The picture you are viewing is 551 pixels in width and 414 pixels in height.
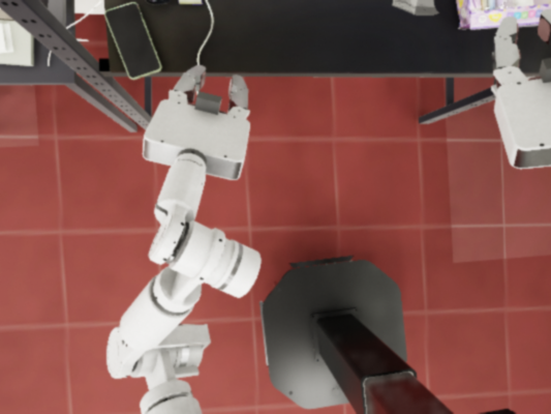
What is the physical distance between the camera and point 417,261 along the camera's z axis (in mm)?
1871

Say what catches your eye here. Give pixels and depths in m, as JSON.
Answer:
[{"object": "phone", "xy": [129, 27], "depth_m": 0.951}]

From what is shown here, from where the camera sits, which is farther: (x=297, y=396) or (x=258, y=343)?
(x=258, y=343)

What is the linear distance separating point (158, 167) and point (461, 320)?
1.471 meters

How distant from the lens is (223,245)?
1.709 feet

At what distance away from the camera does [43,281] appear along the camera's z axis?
5.545 ft

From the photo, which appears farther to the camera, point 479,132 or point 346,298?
point 479,132

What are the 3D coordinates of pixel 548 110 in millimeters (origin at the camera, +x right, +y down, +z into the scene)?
(355, -126, 559)

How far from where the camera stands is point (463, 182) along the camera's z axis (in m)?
1.888

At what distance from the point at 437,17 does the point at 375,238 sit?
1.001 metres

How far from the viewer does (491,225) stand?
6.256 feet

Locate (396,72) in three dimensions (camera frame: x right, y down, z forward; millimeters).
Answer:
(296, -328, 1046)

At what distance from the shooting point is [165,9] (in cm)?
97.1

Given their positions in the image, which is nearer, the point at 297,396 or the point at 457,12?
the point at 457,12

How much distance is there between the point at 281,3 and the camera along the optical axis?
1.002m

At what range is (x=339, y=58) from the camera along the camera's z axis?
3.346ft

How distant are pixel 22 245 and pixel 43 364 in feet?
1.589

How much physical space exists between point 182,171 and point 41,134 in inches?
54.39
